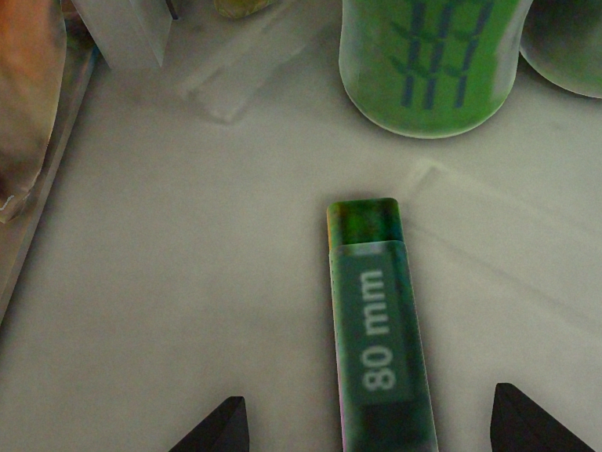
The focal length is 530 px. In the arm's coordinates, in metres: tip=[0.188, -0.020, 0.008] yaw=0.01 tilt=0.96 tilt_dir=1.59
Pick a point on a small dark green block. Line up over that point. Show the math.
Small dark green block: pixel (360, 235)
Going straight down, the gripper lands at: (370, 424)
Offset right in the picture ≈ -0.002 m
Offset up in the picture ≈ 0.048 m
Picture right, in the arm's axes = (cos(yaw), sin(yaw)) = (cos(0.01), sin(0.01)) = (1.000, 0.010)
Picture up, in the arm's axes = (-sin(yaw), cos(yaw)) = (-0.010, 1.000)
Move = offset right * picture right + offset up * picture up = -0.002 * (1.000, 0.010) + 0.048 * (-0.010, 1.000) = (-0.002, 0.048) m
Target = tip + move = (0.188, -0.020) + (-0.002, 0.048) = (0.186, 0.028) m
Distance to move = sqrt((-0.002)^2 + 0.048^2) = 0.048 m
Lined up already (within 0.02 m)? 0.048 >= 0.02, so no
